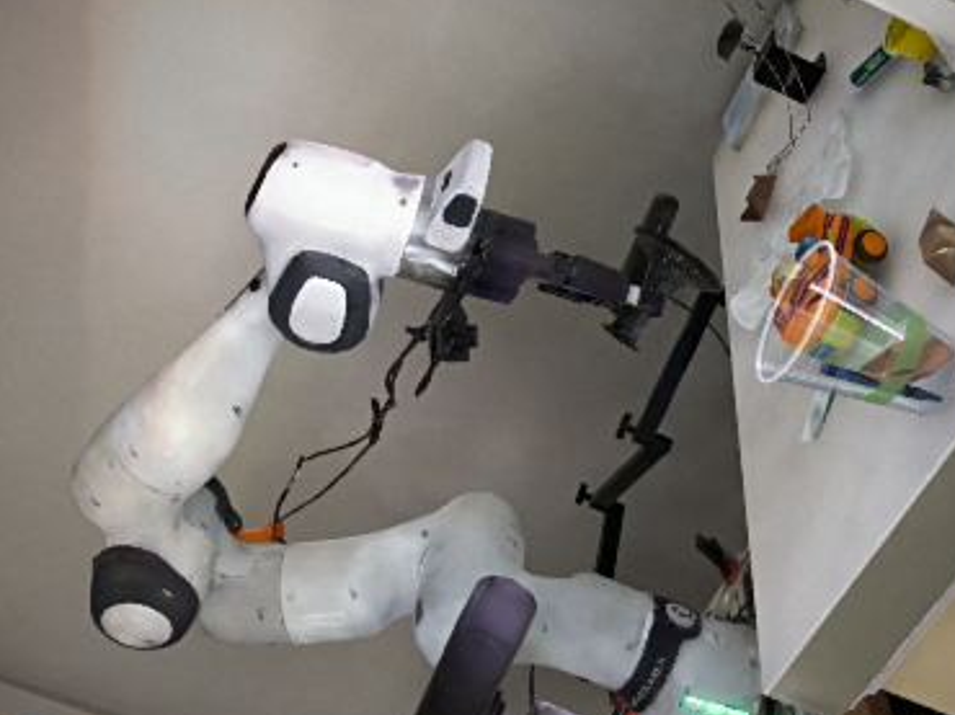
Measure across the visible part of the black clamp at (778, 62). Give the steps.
Physical size ≈ 12.7 cm
Edges: (720, 35), (820, 82)
Size in the image = √((820 - 720)² + (82 - 35)²) = 110 px
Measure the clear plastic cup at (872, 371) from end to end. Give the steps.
Physical size ≈ 12.6 cm
Edges: (777, 297), (928, 414)
Size in the image = √((928 - 777)² + (414 - 297)²) = 191 px
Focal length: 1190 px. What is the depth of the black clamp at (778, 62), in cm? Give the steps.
Depth = focal length × physical size / size in the image = 1190 × 12.7 / 110 = 137.4 cm
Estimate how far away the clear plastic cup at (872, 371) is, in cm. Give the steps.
Depth = focal length × physical size / size in the image = 1190 × 12.6 / 191 = 78.5 cm
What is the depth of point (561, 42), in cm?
175.3
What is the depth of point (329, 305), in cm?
99.6
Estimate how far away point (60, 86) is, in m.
1.836
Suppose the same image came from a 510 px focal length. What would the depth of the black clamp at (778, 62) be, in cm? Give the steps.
Depth = focal length × physical size / size in the image = 510 × 12.7 / 110 = 58.9 cm
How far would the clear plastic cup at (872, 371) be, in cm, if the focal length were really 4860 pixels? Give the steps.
Depth = focal length × physical size / size in the image = 4860 × 12.6 / 191 = 320.6 cm
